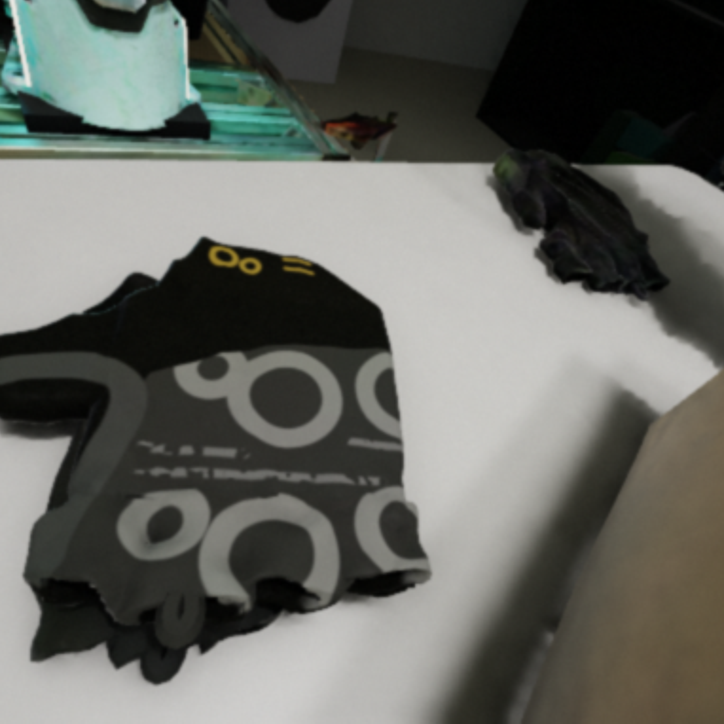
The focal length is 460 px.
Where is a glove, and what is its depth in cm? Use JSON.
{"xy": [215, 434], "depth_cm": 15.5}
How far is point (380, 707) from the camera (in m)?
0.141
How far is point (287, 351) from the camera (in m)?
0.184
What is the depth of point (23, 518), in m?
0.147
